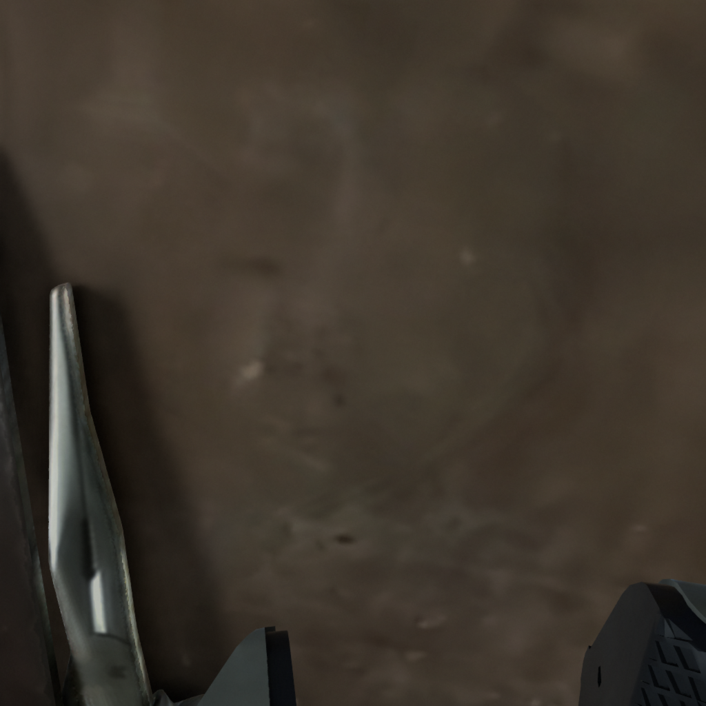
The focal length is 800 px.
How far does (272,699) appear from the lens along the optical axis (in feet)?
0.25

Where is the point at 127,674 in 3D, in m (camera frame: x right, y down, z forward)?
(-0.052, 0.074, 0.185)

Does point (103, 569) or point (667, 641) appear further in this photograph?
point (103, 569)

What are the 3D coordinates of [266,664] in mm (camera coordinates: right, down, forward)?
(-9, 31, 80)

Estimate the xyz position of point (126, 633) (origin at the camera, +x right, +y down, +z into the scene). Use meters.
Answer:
(-0.051, 0.064, 0.183)

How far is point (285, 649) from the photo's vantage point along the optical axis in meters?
0.08

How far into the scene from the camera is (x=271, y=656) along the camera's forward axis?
81 mm

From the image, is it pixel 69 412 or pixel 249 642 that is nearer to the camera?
pixel 249 642

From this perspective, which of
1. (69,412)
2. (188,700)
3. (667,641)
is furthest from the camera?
(188,700)

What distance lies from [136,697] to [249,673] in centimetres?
12.5

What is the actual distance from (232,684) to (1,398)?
0.12 m

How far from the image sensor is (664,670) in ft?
0.21

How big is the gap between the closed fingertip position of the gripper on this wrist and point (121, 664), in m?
0.12

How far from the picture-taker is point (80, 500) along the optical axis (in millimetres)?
177

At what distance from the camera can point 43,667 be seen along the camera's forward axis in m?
0.18

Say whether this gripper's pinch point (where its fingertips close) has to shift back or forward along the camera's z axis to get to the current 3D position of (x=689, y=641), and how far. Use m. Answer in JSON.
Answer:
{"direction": "back", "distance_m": 0.034}

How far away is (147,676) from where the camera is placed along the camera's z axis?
191mm

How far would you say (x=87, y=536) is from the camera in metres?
0.18

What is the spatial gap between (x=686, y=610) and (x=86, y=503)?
0.14 meters

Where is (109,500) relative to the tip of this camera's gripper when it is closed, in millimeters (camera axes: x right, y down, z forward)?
(-64, 0, 84)

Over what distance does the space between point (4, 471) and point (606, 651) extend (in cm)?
13.7

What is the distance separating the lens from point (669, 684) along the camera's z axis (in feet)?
0.21

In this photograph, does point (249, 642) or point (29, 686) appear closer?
point (249, 642)

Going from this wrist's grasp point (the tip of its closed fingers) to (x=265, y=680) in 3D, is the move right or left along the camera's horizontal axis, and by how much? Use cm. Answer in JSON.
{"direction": "left", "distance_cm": 1.8}

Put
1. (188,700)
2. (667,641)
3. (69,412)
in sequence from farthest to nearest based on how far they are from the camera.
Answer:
(188,700)
(69,412)
(667,641)

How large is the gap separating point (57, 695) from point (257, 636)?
0.410ft
